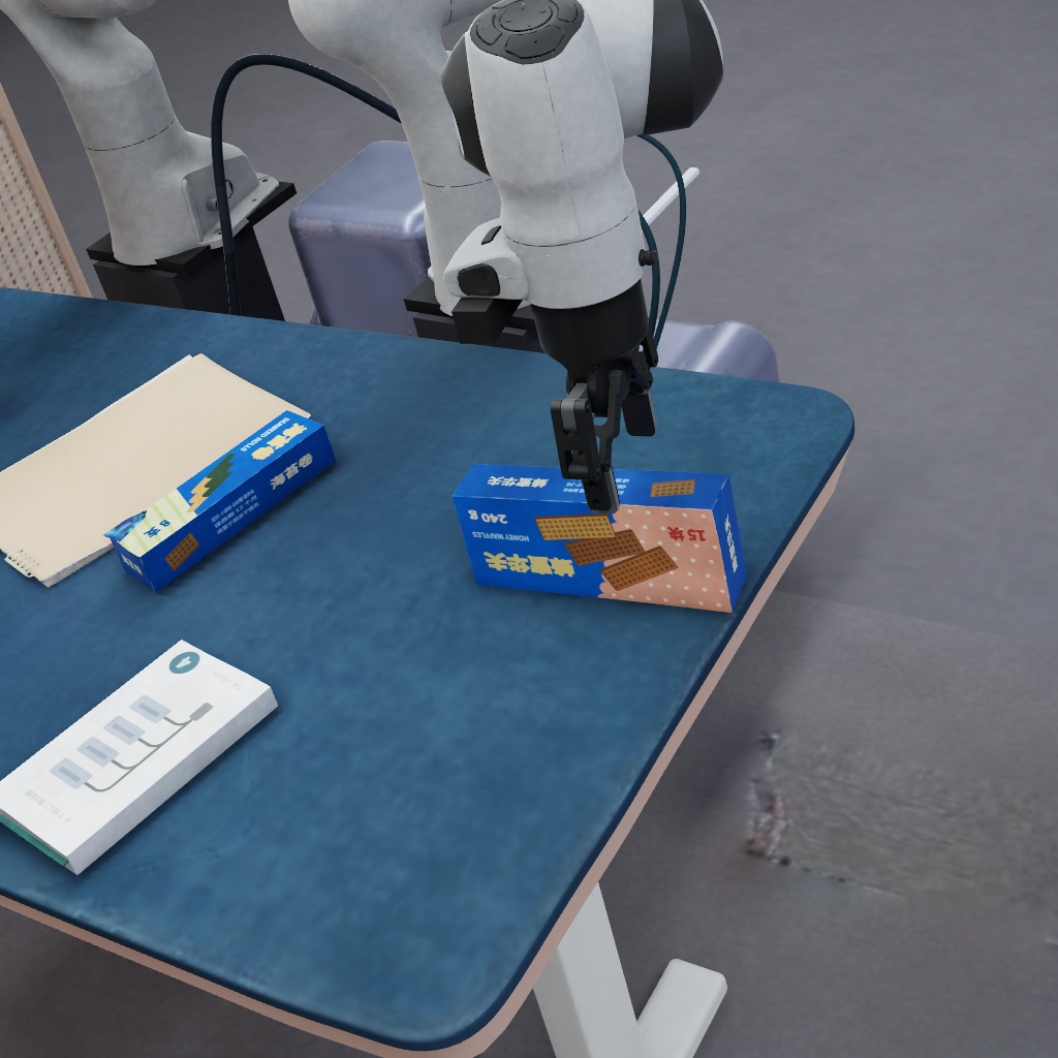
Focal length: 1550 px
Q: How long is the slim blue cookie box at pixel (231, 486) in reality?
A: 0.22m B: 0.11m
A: A
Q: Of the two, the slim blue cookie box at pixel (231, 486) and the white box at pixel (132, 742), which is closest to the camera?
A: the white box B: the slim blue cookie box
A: A
